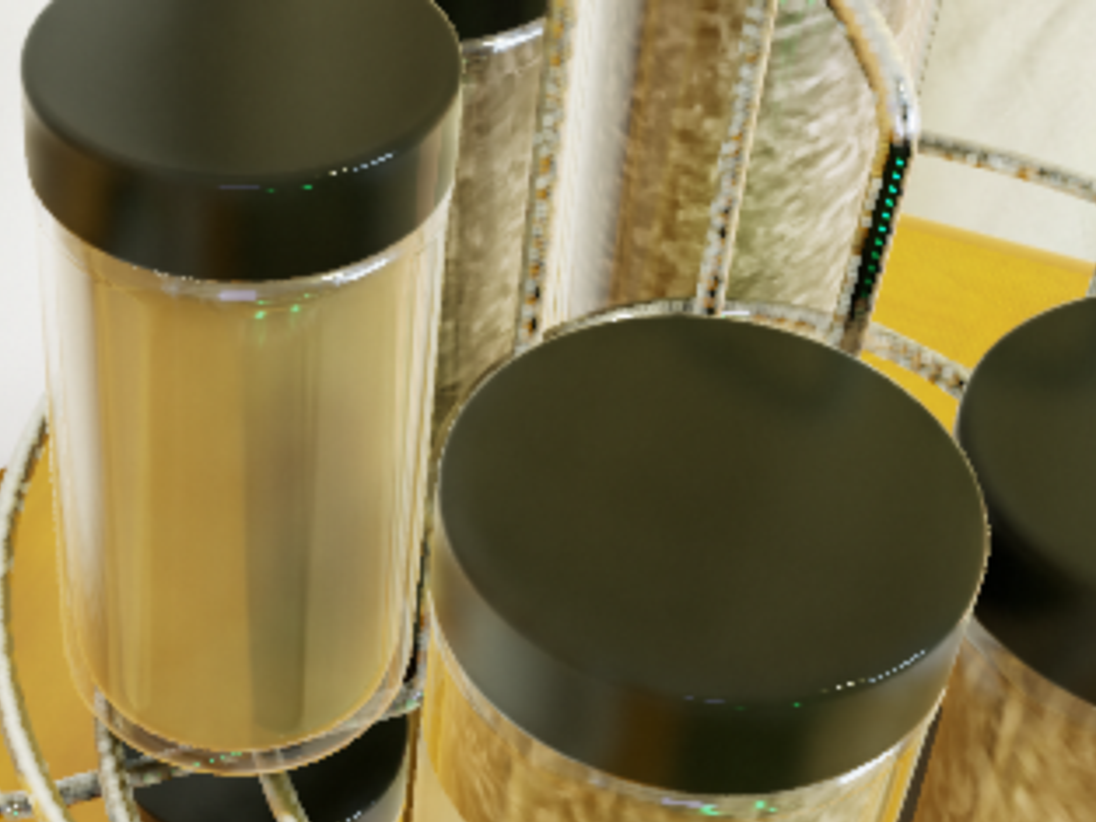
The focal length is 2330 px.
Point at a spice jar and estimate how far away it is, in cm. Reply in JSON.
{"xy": [243, 578], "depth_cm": 25.2}
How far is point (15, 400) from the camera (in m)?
0.517
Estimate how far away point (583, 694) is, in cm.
17.8
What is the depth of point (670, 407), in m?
0.195
